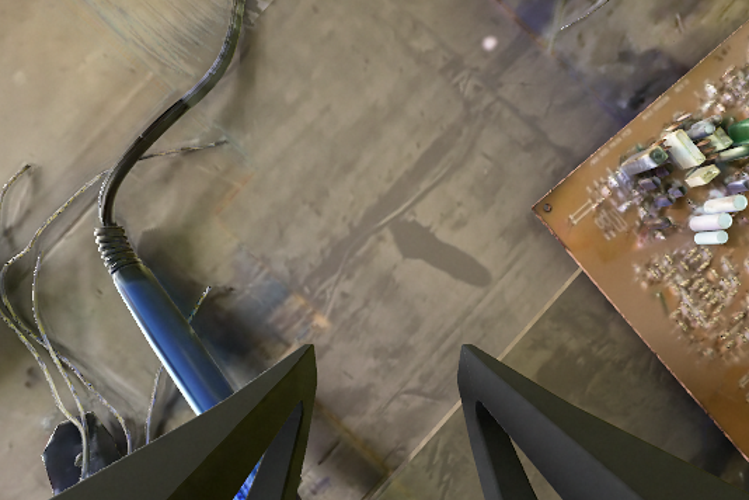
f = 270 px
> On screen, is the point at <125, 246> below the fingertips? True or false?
False.
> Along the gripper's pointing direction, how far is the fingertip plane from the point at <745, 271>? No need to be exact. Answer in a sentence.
That'd be 2 inches.
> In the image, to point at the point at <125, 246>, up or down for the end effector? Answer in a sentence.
I'd say up.
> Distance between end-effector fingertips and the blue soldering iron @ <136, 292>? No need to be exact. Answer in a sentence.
I estimate 4 inches.
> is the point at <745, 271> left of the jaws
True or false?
false
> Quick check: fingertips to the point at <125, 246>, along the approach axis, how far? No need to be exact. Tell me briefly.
Around 2 inches forward.
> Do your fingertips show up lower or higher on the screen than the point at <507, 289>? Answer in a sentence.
The fingertips are lower in the photo.
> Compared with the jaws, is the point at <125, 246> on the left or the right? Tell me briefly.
Left, that's it.
